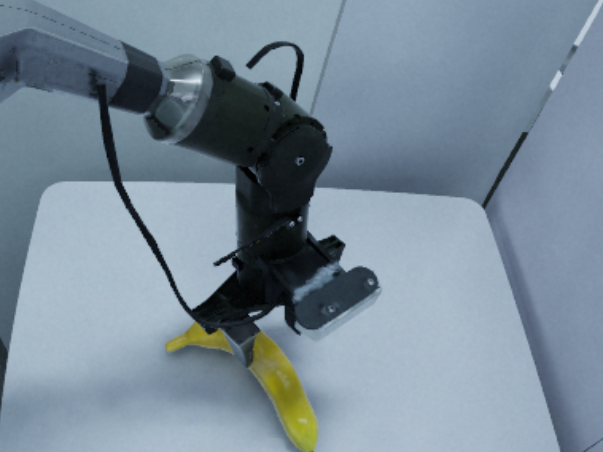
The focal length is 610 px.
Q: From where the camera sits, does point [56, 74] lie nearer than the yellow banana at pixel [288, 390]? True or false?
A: True.
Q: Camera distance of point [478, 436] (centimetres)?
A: 58.6
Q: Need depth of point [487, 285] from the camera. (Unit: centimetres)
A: 72.6
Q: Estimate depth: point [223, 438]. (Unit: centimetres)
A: 55.4
